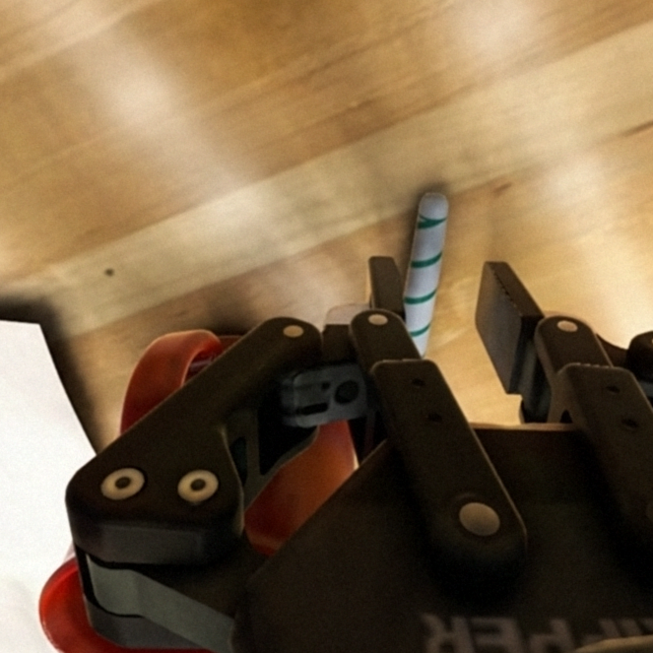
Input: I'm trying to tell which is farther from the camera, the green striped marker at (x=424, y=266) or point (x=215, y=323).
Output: Point (x=215, y=323) is further away.
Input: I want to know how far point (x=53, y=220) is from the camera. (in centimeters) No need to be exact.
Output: Roughly 17 cm from the viewpoint.
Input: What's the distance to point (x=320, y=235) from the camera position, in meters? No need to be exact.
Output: Estimated at 0.18 m.
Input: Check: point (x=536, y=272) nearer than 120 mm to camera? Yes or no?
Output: No
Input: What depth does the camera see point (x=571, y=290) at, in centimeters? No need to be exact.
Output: I'd estimate 19 cm.
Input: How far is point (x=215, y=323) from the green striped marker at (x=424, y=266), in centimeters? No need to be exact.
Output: Straight line: 7 cm.
